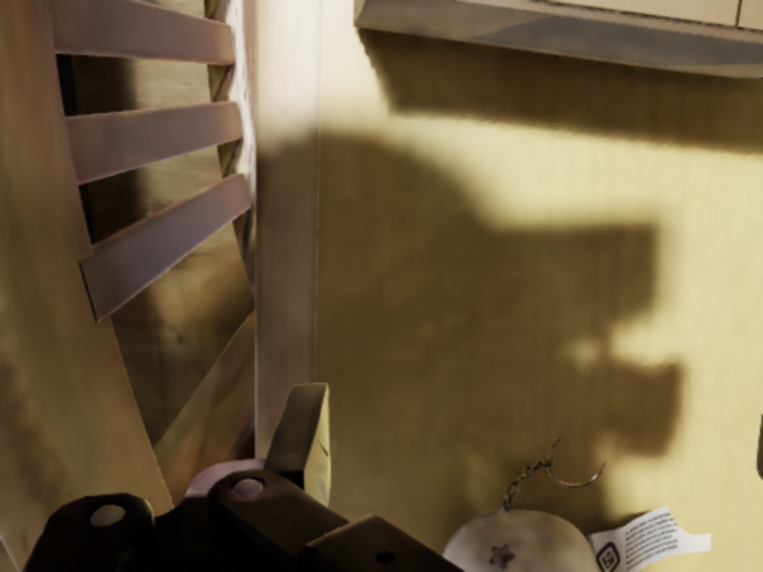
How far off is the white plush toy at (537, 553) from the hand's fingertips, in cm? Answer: Looks like 16.3 cm.
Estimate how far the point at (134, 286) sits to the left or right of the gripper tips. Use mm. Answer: 129 mm left to line up with the point at (134, 286).
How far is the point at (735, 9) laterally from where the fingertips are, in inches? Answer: Just about 1.6 in right.
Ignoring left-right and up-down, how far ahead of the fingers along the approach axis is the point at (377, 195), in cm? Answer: 15.1 cm or so.
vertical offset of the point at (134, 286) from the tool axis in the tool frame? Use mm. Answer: The up/down move of the end effector in its own frame that lines it up with the point at (134, 286) is 13 mm down.
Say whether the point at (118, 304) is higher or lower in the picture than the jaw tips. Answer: In the picture, the point at (118, 304) appears higher than the jaw tips.
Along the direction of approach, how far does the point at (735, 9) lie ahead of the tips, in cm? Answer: It's 1.8 cm.
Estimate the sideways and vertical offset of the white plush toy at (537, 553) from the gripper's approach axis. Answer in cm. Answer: Aligning the claw with the white plush toy at (537, 553) in the gripper's frame takes 2.7 cm right and 11.8 cm down.
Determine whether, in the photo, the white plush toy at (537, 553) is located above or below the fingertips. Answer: The white plush toy at (537, 553) appears below the fingertips in the photo.
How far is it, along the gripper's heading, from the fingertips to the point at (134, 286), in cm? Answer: It's 12.7 cm.
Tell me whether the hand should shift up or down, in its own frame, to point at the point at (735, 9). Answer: For pointing at the point at (735, 9), the required vertical shift in the gripper's own frame is up.
